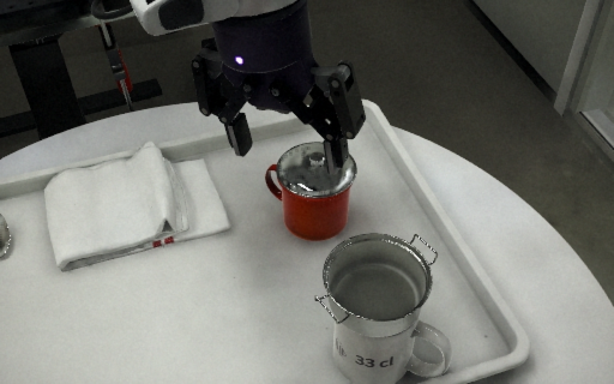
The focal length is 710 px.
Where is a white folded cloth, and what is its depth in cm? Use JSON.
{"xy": [166, 198], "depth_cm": 85.4}
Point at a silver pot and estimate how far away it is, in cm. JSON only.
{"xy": [366, 297], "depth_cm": 67.7}
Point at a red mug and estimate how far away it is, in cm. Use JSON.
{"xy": [309, 223], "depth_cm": 82.8}
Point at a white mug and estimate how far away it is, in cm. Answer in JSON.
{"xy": [378, 360], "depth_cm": 67.7}
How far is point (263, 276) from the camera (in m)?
0.81
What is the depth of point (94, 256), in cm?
83.2
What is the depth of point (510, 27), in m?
2.38
